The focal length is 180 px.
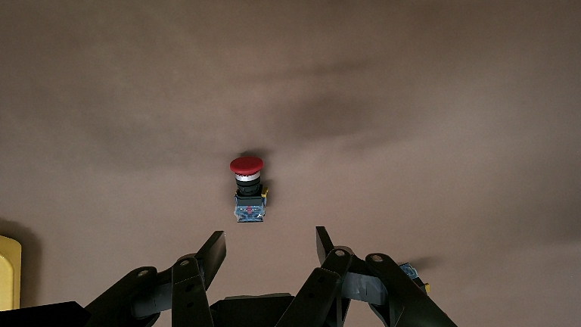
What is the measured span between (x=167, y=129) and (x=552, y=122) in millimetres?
468

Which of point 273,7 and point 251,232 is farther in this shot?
point 251,232

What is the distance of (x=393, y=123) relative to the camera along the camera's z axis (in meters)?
0.220

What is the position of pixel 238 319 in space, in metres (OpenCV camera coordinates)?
(-0.020, 0.059, 0.070)

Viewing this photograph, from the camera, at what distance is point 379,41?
0.189 meters

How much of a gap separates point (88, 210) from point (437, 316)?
14.79 inches

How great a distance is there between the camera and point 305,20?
180 millimetres

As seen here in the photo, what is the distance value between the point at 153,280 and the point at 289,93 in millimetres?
190

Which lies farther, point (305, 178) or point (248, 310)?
point (305, 178)

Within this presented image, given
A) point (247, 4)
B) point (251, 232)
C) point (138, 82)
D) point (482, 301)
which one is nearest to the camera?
point (247, 4)

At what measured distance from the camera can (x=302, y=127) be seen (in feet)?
0.716

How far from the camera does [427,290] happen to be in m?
0.277

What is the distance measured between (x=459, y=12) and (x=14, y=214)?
1.928 ft

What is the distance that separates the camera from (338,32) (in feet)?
0.606

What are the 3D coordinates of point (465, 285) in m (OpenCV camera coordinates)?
(0.320, 0.223, 0.334)

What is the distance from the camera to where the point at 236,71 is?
194 millimetres

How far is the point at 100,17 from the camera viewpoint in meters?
0.173

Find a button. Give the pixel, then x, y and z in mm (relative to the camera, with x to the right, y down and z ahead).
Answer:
(254, 207), at (-43, 52, 221)
